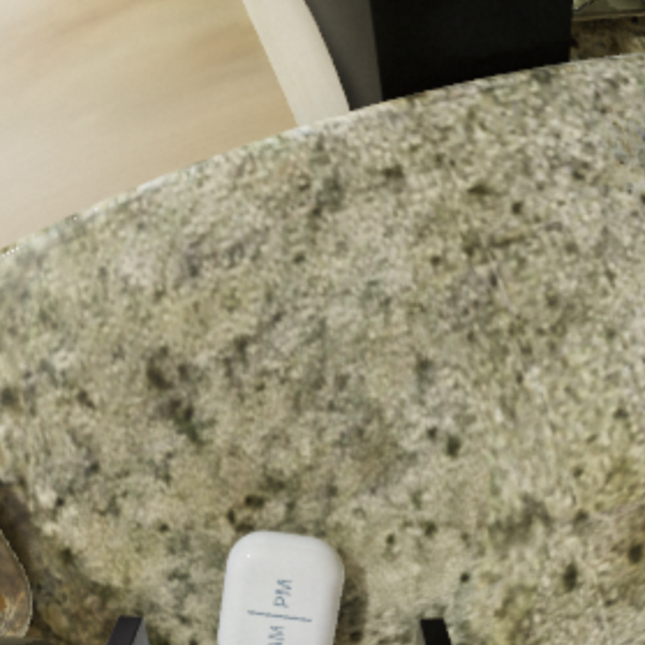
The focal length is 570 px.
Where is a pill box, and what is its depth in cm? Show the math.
Position in the image: (283, 588)
Opposite edges: (222, 597), (339, 612)
Size in the image = sqrt((339 - 222)**2 + (612 - 597)**2) = 118 px
Physical size ~ 4.5 cm
Depth = focal length * physical size / size in the image = 570 * 4.5 / 118 = 21.7 cm
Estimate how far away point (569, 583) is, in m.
0.23
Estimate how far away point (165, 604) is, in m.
0.22
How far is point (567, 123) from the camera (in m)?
0.23
